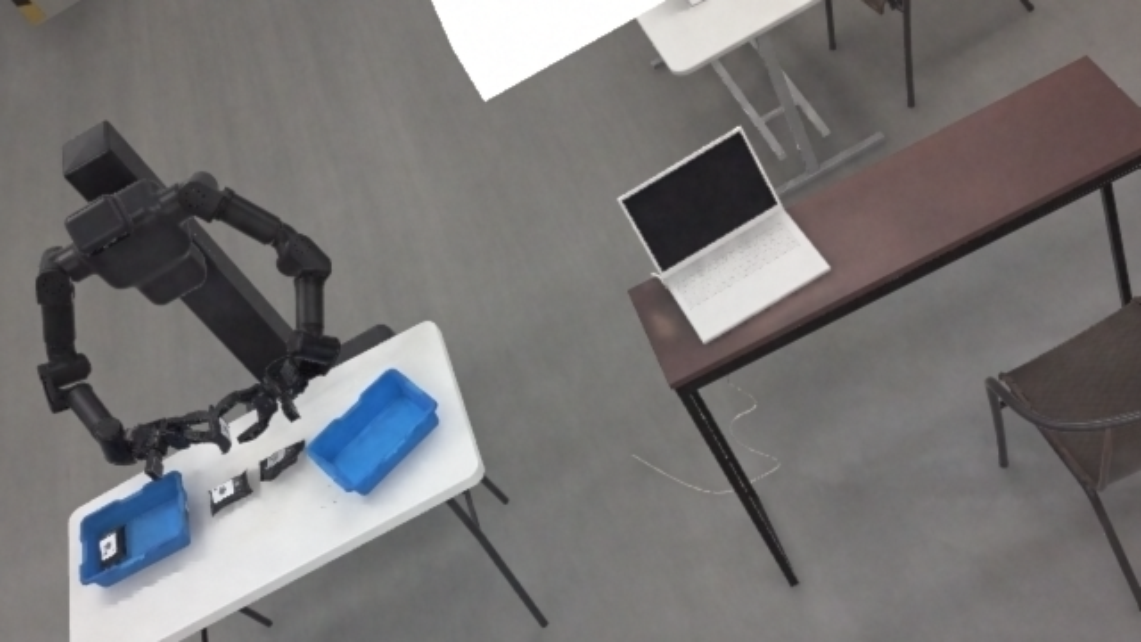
The breadth of the laptop at column 722, row 243 is about 0.33 m.
The estimated depth of the blue bin at column 375, row 428 from the camera is 3.62 m.
The actual distance between the chair at column 1001, row 403 and the desk at column 972, row 211 is close to 0.59 m.
The object referred to as the blue bin at column 375, row 428 is roughly 0.32 m long.
A string stretched from the laptop at column 722, row 243 to the black packet at column 116, row 544 would measure 1.82 m.
